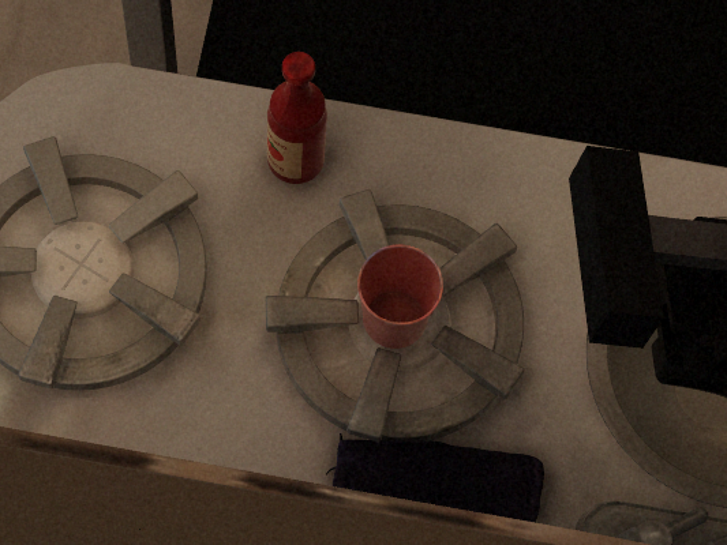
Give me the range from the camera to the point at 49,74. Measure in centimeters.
Close to 108.0 cm.
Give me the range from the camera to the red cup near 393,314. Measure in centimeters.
Close to 102.0 cm.
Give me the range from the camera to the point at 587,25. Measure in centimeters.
Close to 167.0 cm.
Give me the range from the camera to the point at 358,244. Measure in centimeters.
Close to 103.3 cm.
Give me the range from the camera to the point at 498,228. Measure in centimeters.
Close to 103.3 cm.
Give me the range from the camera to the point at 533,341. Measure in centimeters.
Close to 103.6 cm.
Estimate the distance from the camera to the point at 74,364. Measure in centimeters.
Roughly 101.0 cm from the viewpoint.
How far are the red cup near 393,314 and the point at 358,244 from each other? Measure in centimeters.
I get 4.3 cm.
